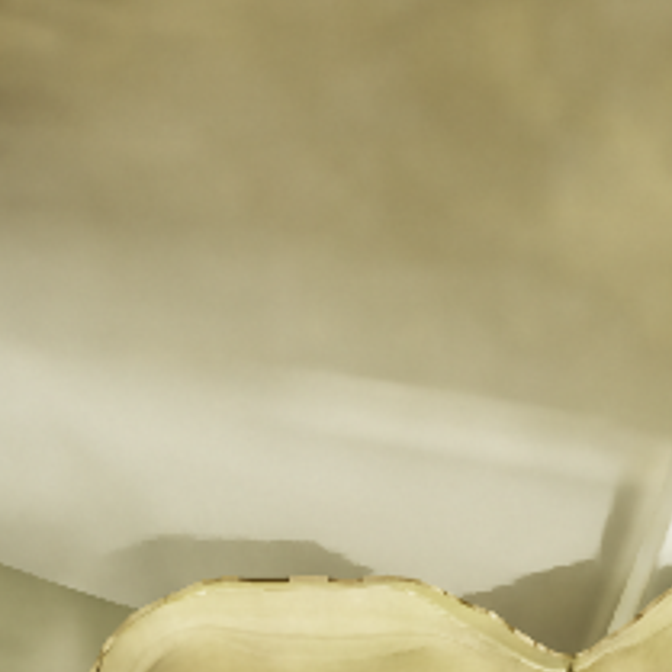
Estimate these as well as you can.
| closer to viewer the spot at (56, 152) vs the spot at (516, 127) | spot at (516, 127) |
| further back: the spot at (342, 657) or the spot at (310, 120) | spot at (310, 120) |
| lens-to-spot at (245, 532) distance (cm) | 20.6 |
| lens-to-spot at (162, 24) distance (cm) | 15.2 |
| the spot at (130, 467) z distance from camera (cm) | 21.0 |
